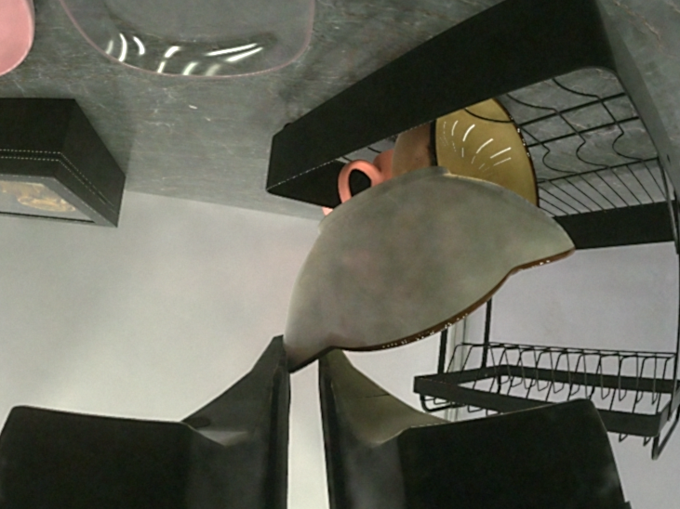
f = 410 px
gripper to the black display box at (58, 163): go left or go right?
left
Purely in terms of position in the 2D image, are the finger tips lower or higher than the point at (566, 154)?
lower
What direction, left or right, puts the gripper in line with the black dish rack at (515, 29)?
right
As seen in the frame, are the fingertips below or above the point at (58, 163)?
below
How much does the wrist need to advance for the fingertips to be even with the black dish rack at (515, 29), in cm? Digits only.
8.7
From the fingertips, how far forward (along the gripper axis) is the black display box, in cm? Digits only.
20.3
